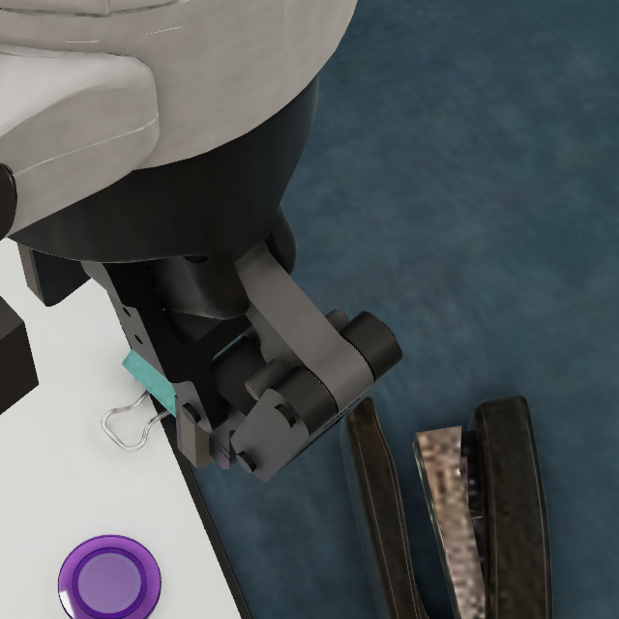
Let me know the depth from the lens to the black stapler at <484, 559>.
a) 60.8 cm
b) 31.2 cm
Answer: a
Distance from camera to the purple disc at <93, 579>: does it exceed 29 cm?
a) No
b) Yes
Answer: b
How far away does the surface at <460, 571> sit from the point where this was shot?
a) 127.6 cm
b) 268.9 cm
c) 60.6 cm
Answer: c
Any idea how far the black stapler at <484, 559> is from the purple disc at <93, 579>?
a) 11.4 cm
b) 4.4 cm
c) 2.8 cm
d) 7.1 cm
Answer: a
